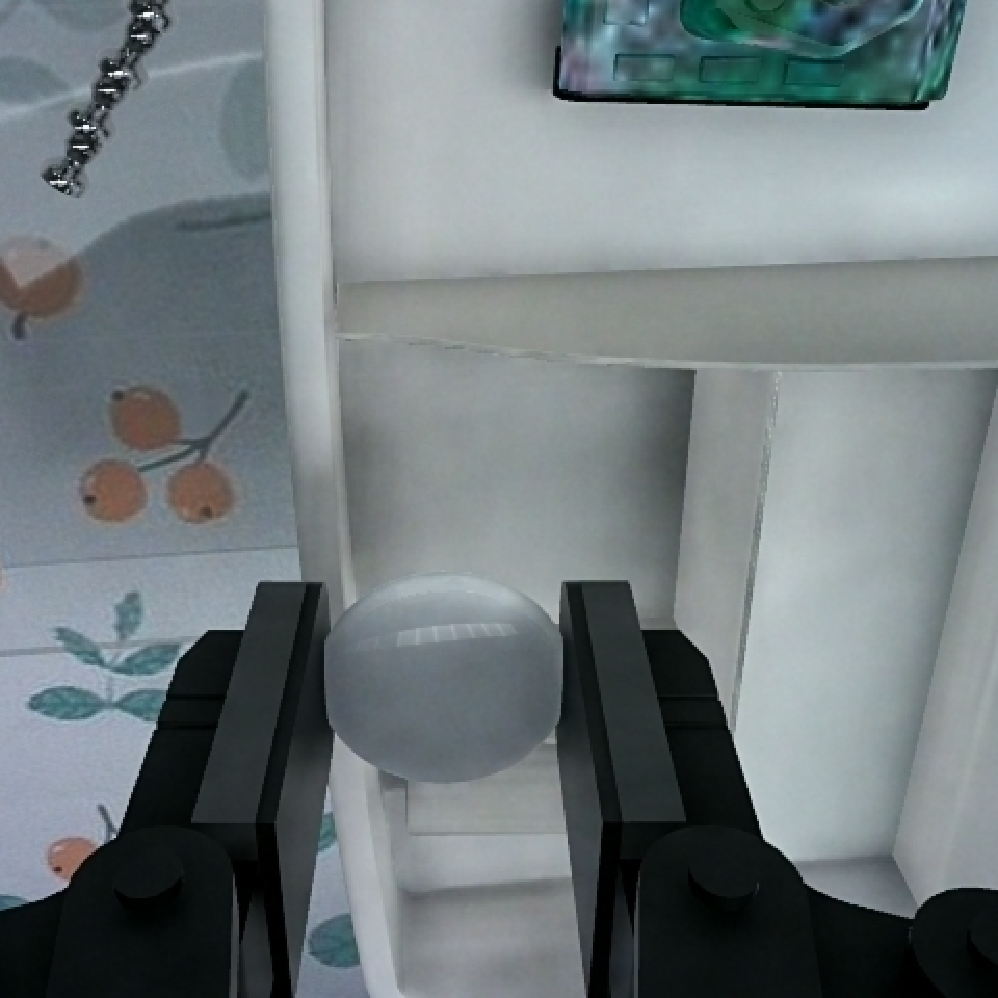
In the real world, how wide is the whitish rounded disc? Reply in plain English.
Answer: The width of the whitish rounded disc is 25 mm.
